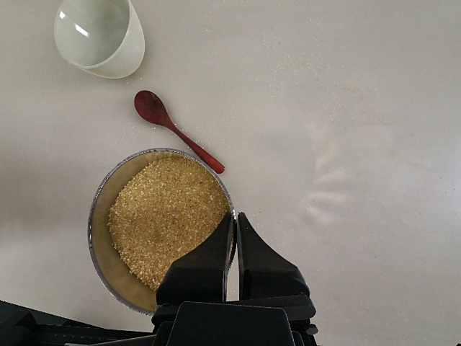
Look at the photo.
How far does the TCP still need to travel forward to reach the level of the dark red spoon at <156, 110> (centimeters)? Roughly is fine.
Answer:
13 centimeters
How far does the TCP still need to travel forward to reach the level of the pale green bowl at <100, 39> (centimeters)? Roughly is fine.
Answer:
16 centimeters
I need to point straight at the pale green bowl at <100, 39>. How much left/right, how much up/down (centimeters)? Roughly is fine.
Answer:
Left 23 centimeters, up 23 centimeters
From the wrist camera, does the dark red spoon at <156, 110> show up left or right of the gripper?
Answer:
Left
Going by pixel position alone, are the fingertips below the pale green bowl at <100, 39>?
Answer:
Yes
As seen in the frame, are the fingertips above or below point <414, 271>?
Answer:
Above
